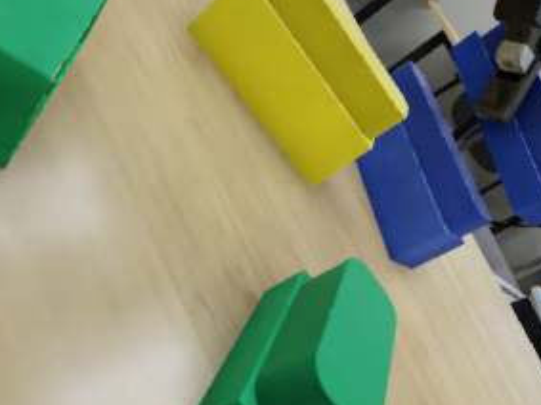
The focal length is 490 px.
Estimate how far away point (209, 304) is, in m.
0.155
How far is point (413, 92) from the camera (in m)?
0.315
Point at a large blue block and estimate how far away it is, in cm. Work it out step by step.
Position in the image: (427, 205)
Opposite edges: (364, 187), (456, 143)
Size in pixels = √((456 − 364)² + (187 − 143)²) = 102 px
Physical size ≈ 6.3 cm
Depth = focal length × physical size ÷ size in pixels = 490 × 6.3 ÷ 102 = 30.3 cm
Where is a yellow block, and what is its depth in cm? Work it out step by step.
Position in the image: (285, 37)
Opposite edges: (248, 106), (354, 23)
Size in pixels = √((354 − 248)² + (106 − 23)²) = 135 px
Physical size ≈ 6.3 cm
Depth = focal length × physical size ÷ size in pixels = 490 × 6.3 ÷ 135 = 22.9 cm
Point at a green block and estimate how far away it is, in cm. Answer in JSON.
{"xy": [291, 375], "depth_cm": 11.9}
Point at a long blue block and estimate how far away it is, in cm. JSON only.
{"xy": [526, 149], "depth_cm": 26.9}
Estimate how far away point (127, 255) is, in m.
0.138
